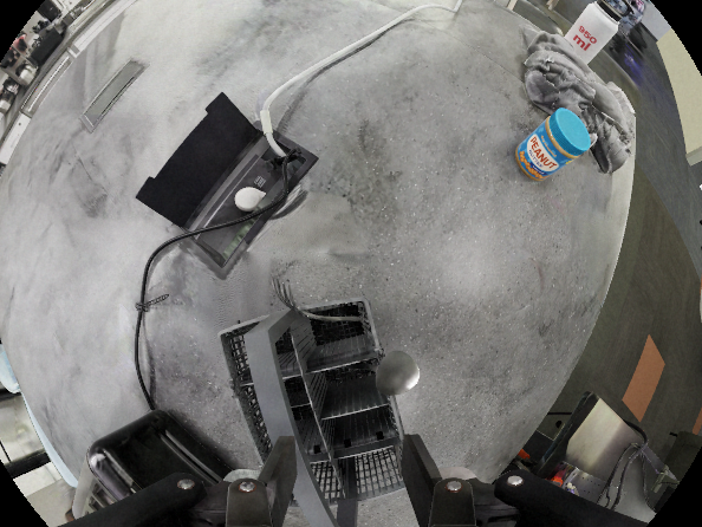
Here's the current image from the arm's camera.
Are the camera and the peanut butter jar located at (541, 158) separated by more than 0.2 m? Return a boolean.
True

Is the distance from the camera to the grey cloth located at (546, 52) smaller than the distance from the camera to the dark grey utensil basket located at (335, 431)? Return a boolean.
False

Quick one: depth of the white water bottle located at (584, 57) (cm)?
36.1 cm.

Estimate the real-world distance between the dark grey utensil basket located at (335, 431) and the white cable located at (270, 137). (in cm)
41.4 cm.

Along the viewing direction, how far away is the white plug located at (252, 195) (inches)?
15.1 in.

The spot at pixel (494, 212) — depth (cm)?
37.9 cm.

